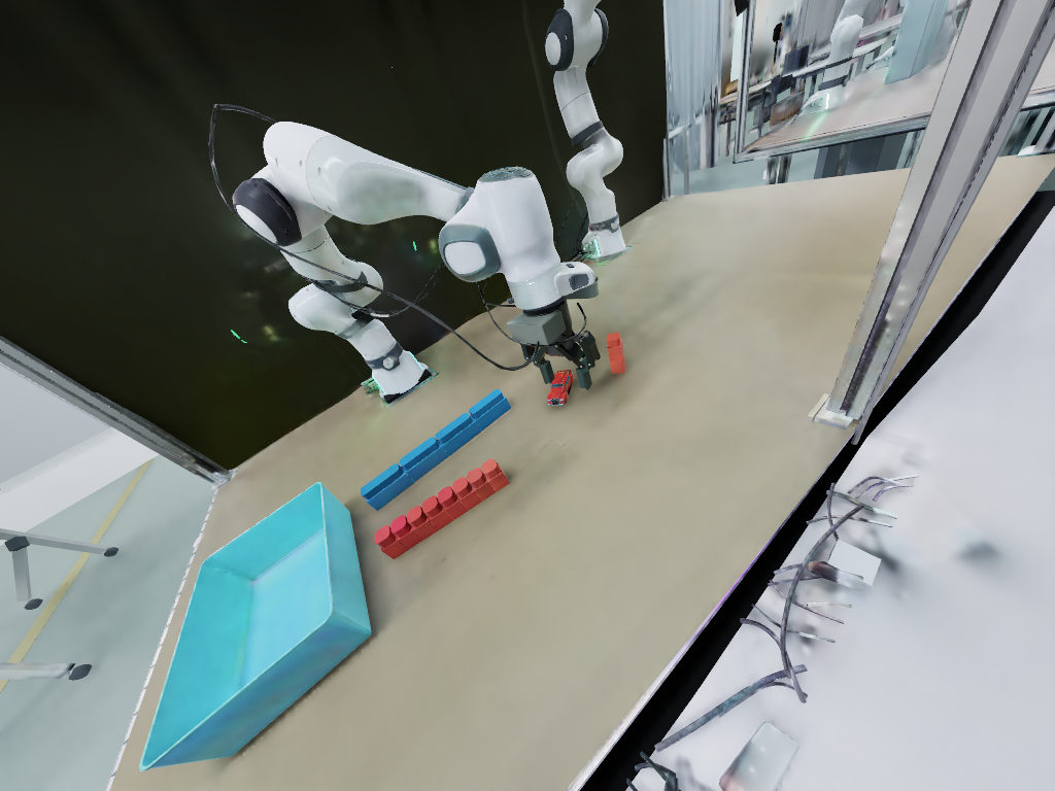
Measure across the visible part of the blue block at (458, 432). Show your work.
Real size ≈ 9.3 cm
Endpoints: (441, 445), (473, 421)
Size in pixels = √((473 − 441)² + (445 − 421)²) = 40 px
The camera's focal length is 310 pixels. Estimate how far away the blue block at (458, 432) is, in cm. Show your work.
Depth = focal length × real size ÷ size in pixels = 310 × 9.3 ÷ 40 = 72.1 cm
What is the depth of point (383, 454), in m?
0.83
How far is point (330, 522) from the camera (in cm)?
57.9
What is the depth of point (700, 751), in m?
0.34
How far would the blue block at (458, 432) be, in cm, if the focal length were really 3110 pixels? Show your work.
Depth = focal length × real size ÷ size in pixels = 3110 × 9.3 ÷ 40 = 723.1 cm
